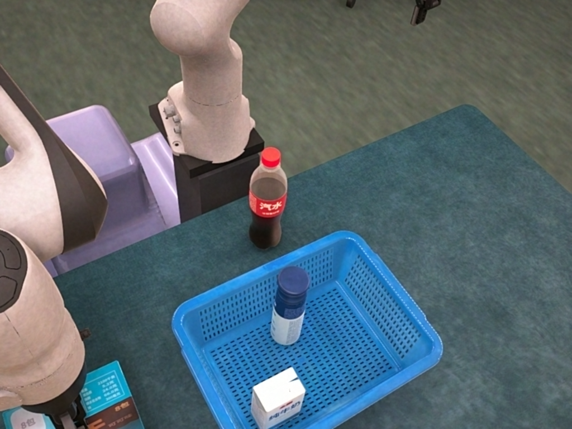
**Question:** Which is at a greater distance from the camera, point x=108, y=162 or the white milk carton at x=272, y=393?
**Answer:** point x=108, y=162

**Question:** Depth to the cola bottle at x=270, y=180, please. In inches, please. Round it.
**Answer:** approx. 37 in

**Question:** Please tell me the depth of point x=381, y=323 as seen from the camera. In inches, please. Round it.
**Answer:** approx. 39 in

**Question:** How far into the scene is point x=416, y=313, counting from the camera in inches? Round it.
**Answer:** approx. 36 in

